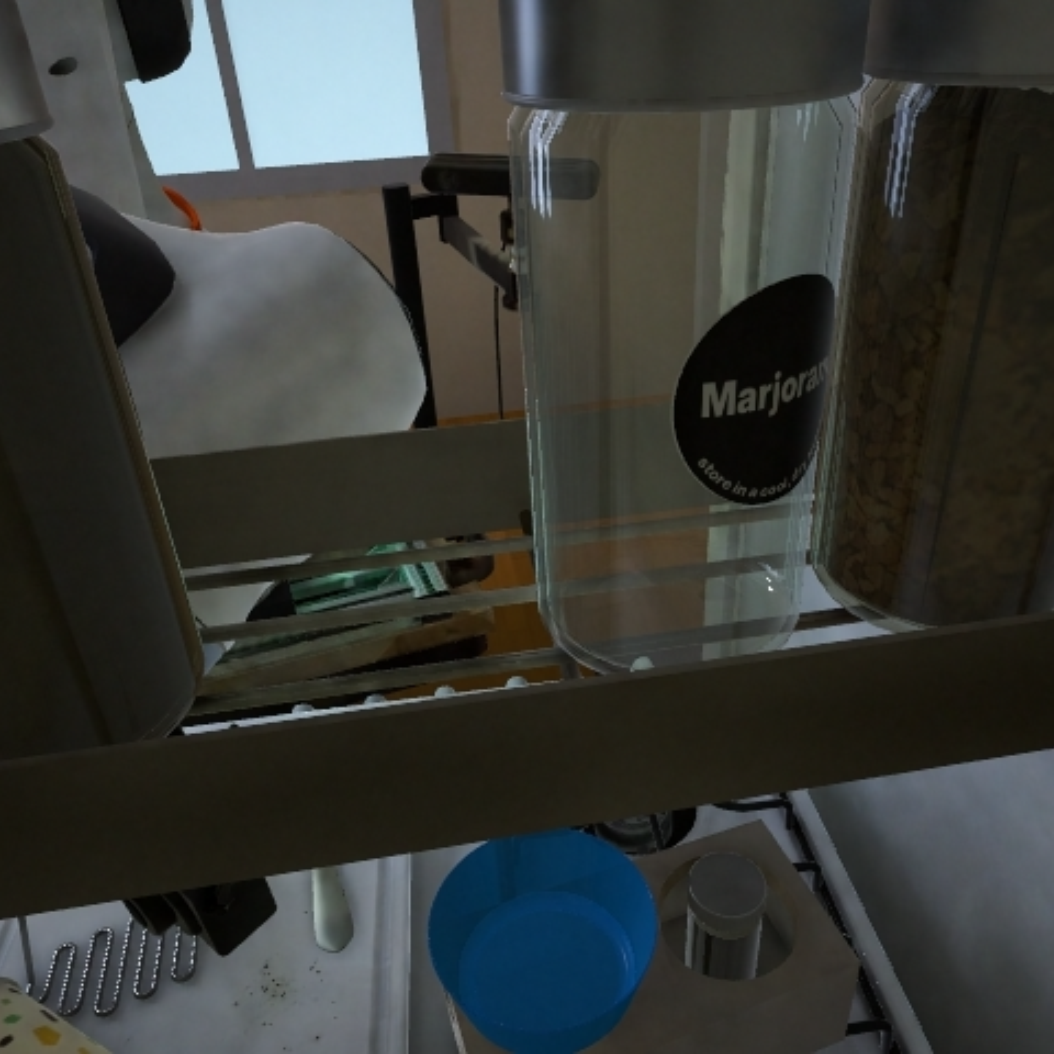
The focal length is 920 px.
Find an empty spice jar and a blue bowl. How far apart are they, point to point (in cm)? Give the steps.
Empty spice jar: pixel (677, 409), depth ≈ 11.0 cm
Blue bowl: pixel (567, 945), depth ≈ 51.9 cm
Offset across the image ≈ 25.0 cm
Depth offset = 51.9 − 11.0 = 40.9 cm
Total distance = √(offset across the image² + depth offset²) = √(25.0² + 40.9²) = 47.9 cm
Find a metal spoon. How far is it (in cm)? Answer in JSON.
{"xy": [337, 916], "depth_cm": 60.6}
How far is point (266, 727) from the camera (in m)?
0.11
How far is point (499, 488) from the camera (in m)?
0.19
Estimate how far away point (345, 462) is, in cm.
18.1
